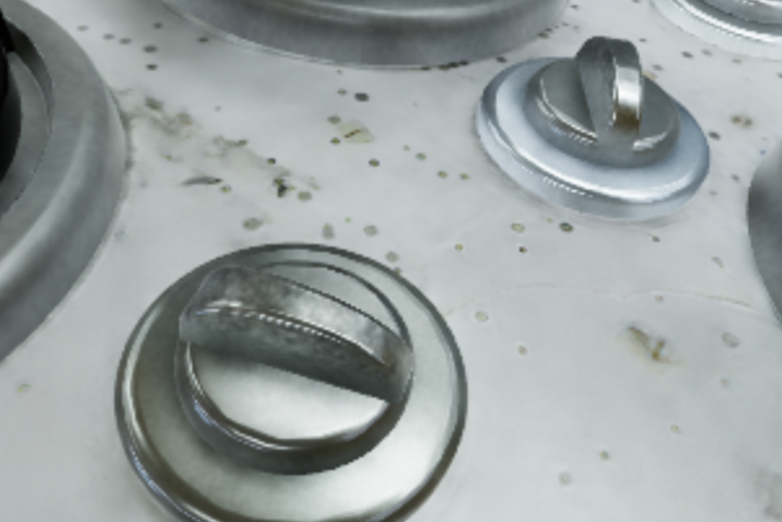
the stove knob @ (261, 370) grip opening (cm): 3.4
